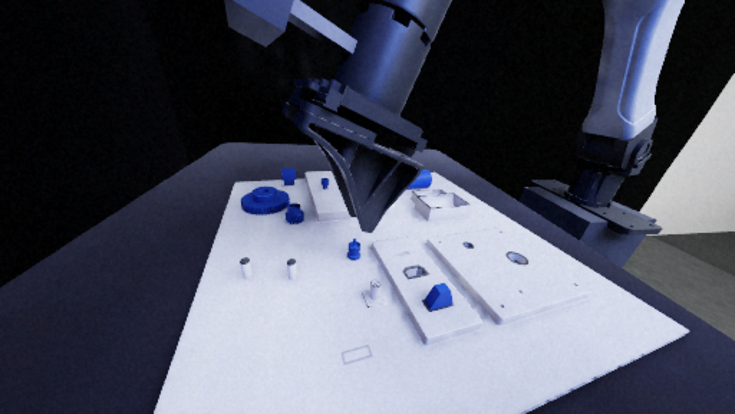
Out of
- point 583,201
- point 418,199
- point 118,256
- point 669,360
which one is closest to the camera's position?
point 669,360

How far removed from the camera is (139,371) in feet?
0.49

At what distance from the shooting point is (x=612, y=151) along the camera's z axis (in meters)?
0.37

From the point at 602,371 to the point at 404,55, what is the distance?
25.1 cm

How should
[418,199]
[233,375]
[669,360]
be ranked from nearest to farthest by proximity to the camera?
1. [233,375]
2. [669,360]
3. [418,199]

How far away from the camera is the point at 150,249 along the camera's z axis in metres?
0.25

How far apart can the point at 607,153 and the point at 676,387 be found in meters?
0.34

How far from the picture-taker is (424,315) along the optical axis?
0.18 meters

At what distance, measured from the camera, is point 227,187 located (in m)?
0.39

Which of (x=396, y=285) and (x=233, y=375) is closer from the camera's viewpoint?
(x=233, y=375)

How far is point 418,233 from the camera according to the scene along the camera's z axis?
30.0 centimetres

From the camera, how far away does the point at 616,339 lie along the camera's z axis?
187 mm

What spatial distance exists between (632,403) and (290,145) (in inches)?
26.76

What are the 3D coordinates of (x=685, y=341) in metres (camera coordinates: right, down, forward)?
(0.261, 0.110, 0.198)

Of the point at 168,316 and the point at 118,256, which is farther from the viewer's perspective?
the point at 118,256

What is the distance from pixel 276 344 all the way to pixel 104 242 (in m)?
0.24

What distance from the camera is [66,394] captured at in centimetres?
13.7

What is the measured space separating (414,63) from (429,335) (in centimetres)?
18.8

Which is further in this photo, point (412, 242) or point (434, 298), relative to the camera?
point (412, 242)

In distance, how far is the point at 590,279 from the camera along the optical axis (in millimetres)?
248

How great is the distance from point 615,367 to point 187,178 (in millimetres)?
558

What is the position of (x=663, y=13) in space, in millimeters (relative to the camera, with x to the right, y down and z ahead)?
(318, -207, 259)

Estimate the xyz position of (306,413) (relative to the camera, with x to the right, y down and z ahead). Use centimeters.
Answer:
(-3.4, 11.3, 13.2)
